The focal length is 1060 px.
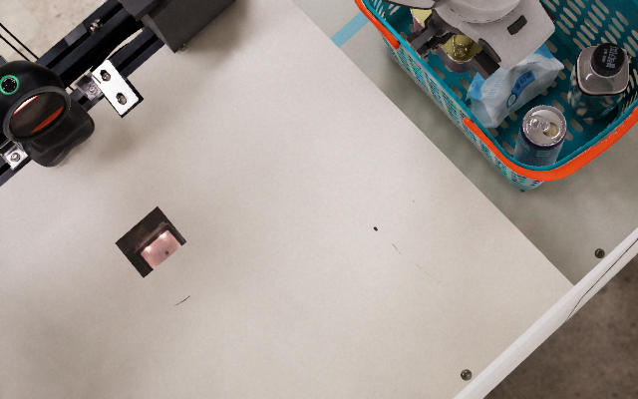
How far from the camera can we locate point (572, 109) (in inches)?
56.91

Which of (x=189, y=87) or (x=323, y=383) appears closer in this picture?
(x=323, y=383)

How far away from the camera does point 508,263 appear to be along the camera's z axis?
128.6 cm

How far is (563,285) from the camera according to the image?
4.175 ft

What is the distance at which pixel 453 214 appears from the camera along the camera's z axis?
1307mm

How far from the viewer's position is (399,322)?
4.210 ft

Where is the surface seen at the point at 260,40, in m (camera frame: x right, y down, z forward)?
(-0.076, -0.209, 1.387)

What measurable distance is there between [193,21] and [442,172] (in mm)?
374

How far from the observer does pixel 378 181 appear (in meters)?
1.327

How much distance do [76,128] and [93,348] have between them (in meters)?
0.283

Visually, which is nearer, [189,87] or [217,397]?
[217,397]

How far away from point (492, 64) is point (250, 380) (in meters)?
0.495

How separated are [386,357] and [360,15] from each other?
528 mm

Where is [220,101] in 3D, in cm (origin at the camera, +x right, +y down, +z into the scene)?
(-12.8, -12.8, 137.3)

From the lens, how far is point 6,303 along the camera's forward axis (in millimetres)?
1341

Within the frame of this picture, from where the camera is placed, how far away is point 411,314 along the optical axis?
1284mm

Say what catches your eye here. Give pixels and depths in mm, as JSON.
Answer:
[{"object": "bottle", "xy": [591, 93], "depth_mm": 1345}, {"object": "round black barcode scanner", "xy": [29, 121], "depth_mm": 1279}]

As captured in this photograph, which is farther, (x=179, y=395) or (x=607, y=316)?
(x=607, y=316)
